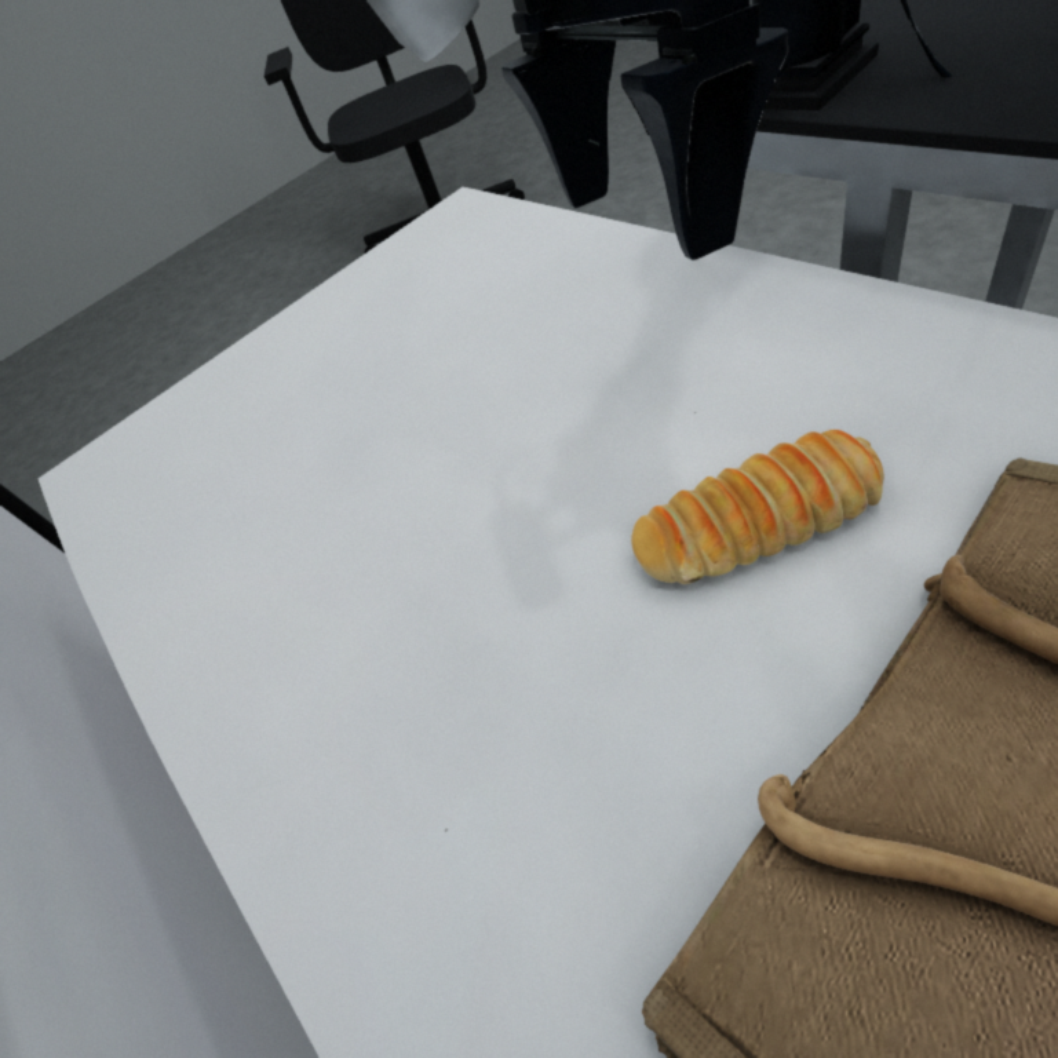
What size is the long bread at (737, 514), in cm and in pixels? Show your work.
Actual size ≈ 15.7 cm
Endpoints: (636, 557), (877, 457)
Size in the image = √((877 − 636)² + (557 − 457)²) = 261 px
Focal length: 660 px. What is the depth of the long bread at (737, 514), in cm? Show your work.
Depth = focal length × actual size ÷ size in the image = 660 × 15.7 ÷ 261 = 39.7 cm
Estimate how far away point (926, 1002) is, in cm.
23.5
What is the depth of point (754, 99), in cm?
23.4
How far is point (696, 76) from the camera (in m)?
0.216
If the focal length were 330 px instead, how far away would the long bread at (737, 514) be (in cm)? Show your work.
Depth = focal length × actual size ÷ size in the image = 330 × 15.7 ÷ 261 = 19.9 cm
